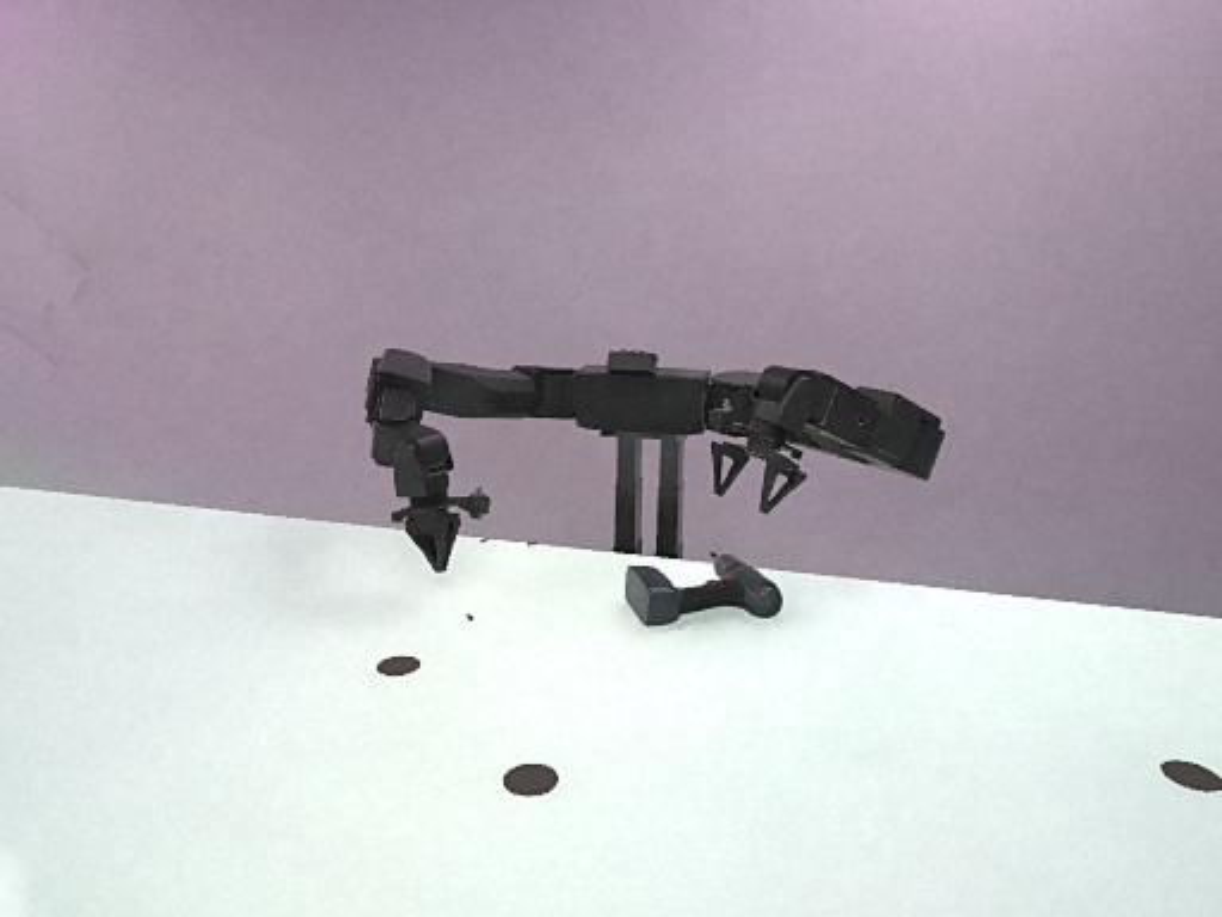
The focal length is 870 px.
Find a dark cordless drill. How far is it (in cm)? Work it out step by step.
Position in the image: (762, 598)
Edges: (625, 594), (772, 582)
Apparent size = √((772 - 625)² + (594 - 582)²) = 147 px
Real size ≈ 21.2 cm
Depth = focal length · real size / apparent size = 870 · 21.2 / 147 = 125.5 cm
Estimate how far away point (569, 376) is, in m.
1.756
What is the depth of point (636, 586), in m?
1.244
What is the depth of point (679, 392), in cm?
168.3
